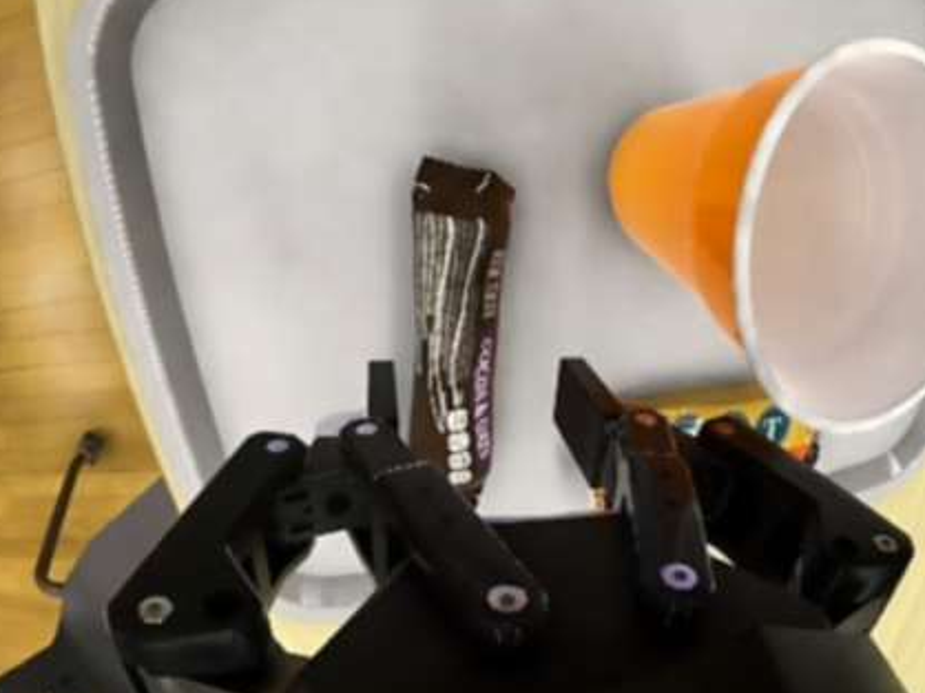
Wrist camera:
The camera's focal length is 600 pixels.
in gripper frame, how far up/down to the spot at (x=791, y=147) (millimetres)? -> The TCP, moving up or down in the end effector's frame to center on the spot at (x=791, y=147), needs to go 77 mm up.
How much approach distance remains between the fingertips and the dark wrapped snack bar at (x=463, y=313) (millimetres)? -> The dark wrapped snack bar at (x=463, y=313) is 35 mm ahead.
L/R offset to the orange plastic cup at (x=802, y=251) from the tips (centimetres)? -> Roughly 11.6 cm right.
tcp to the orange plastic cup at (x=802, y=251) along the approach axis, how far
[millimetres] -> 9 mm more.
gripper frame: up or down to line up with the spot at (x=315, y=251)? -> In gripper coordinates, the vertical direction toward the spot at (x=315, y=251) is up.
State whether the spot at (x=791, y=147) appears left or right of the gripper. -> Easy: right.
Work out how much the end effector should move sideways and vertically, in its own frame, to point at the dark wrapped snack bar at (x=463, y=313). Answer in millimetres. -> To center the dark wrapped snack bar at (x=463, y=313) on the tool axis, the gripper moves 1 mm right and 11 mm up.
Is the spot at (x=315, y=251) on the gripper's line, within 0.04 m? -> No.
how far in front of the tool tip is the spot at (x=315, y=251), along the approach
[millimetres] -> 61 mm.
